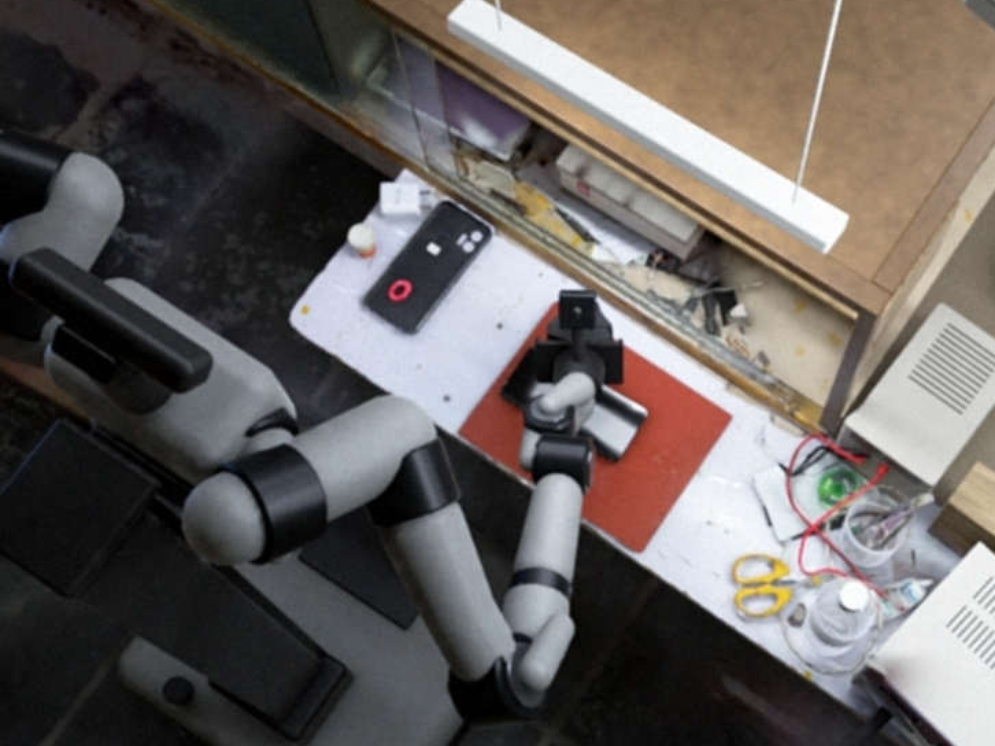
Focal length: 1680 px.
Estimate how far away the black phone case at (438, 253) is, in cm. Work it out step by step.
Real size ≈ 17.8 cm
Edges: (385, 322), (470, 213)
Size in the image = √((470 - 385)² + (322 - 213)²) = 138 px
Depth = focal length · real size / size in the image = 1680 · 17.8 / 138 = 216.7 cm
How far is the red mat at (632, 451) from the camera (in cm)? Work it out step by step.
Real size ≈ 20.8 cm
Edges: (587, 520), (679, 380)
Size in the image = √((679 - 587)² + (520 - 380)²) = 168 px
Depth = focal length · real size / size in the image = 1680 · 20.8 / 168 = 208.0 cm
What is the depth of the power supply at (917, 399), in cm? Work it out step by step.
Real size ≈ 12.1 cm
Edges: (884, 375), (970, 438)
Size in the image = √((970 - 884)² + (438 - 375)²) = 107 px
Depth = focal length · real size / size in the image = 1680 · 12.1 / 107 = 190.0 cm
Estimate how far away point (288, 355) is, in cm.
280.9
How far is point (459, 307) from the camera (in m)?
2.073
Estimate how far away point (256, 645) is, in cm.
202.5
